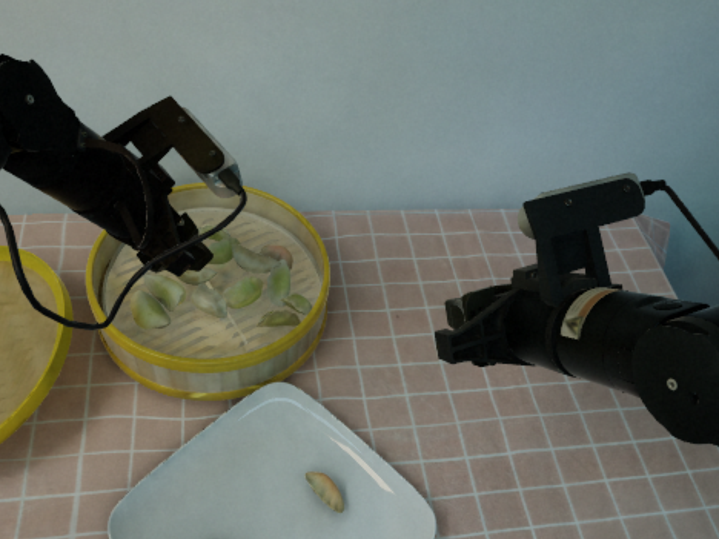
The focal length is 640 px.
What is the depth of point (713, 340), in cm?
28.0
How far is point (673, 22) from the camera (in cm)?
68.6
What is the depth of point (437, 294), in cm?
78.5
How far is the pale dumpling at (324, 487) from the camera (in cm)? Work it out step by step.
Physical span ≈ 4.7 cm
Edges: (308, 471), (343, 507)
Apparent span = √((343 − 308)² + (507 − 471)²) = 50 px
Distance from the camera = focal length × physical span / apparent span = 640 × 4.7 / 50 = 60.2 cm
